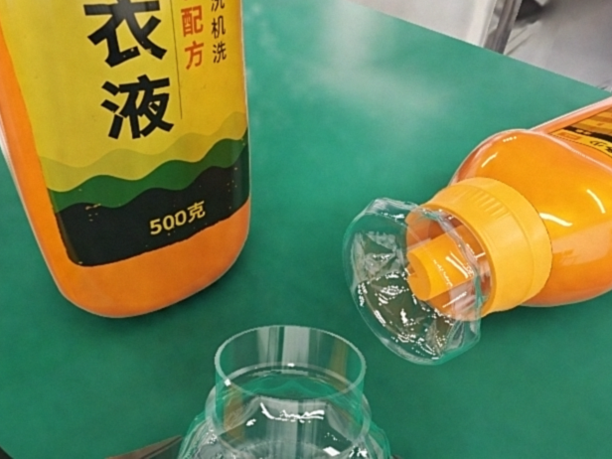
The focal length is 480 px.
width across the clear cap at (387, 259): 5.8 cm.
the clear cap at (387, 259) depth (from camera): 17.7 cm.
